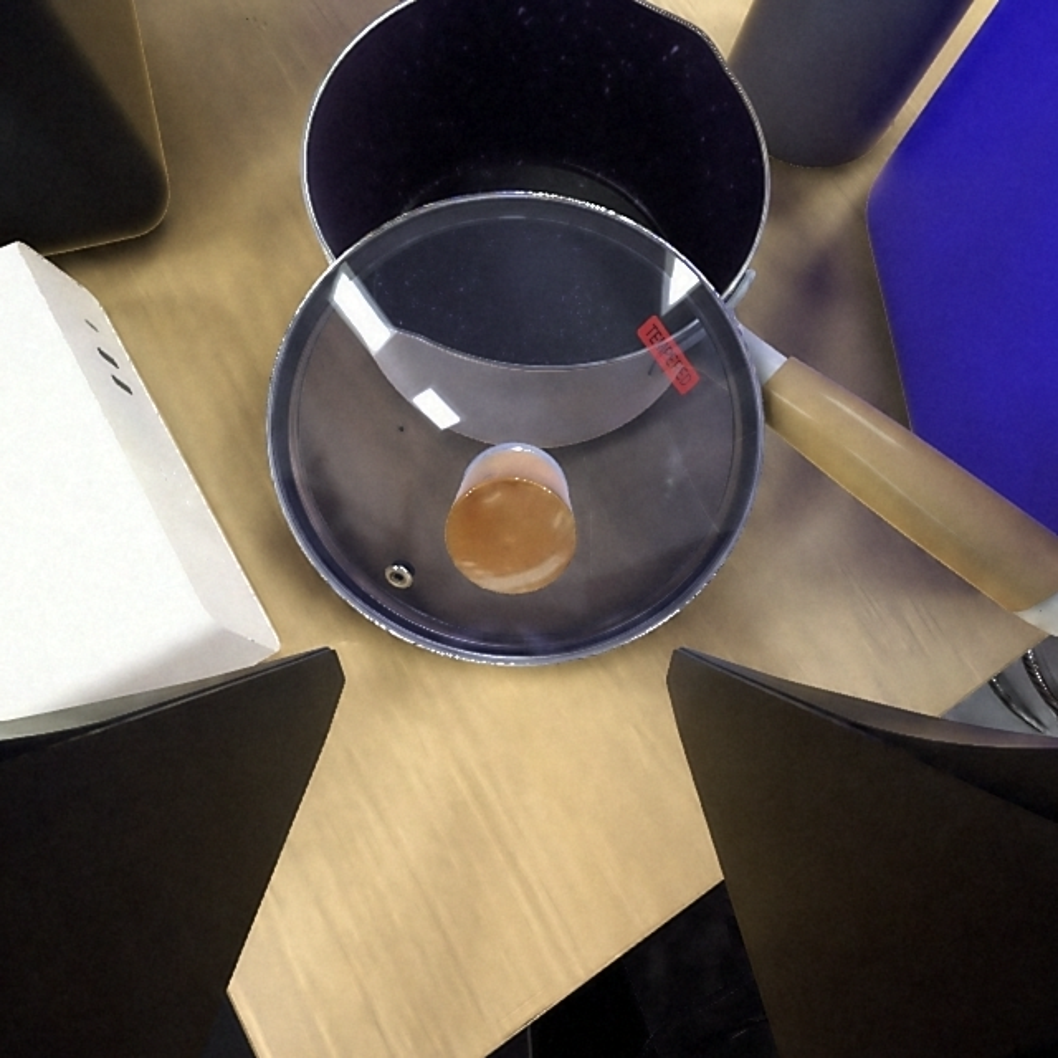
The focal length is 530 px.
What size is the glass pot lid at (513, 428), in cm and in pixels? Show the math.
Actual size ~ 16.9 cm
Endpoints: (264, 428), (765, 428)
Apparent size = 765 - 264 = 501 px
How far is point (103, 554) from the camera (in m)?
0.17
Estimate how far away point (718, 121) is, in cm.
20.8
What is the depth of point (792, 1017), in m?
0.07
